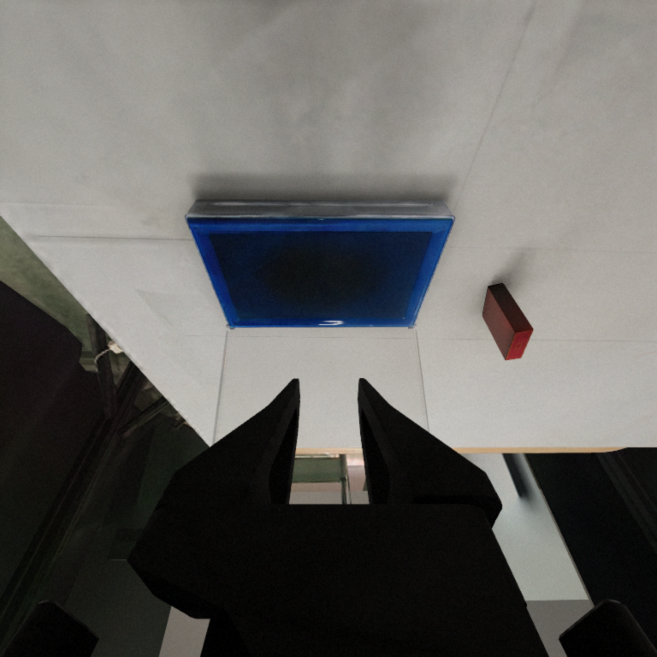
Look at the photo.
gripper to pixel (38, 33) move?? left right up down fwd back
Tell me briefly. 0.11m to the left, 0.14m up and 0.03m forward, relative to the hand.
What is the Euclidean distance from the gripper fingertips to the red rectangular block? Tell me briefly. Something like 0.12m.
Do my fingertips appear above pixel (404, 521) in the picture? Yes.
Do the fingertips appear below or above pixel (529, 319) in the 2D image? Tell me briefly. The fingertips appear below pixel (529, 319) in the 2D image.
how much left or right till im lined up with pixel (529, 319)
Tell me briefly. 0.16m to the right or so.
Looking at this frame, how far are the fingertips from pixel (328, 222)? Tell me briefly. 0.08m from the fingertips.
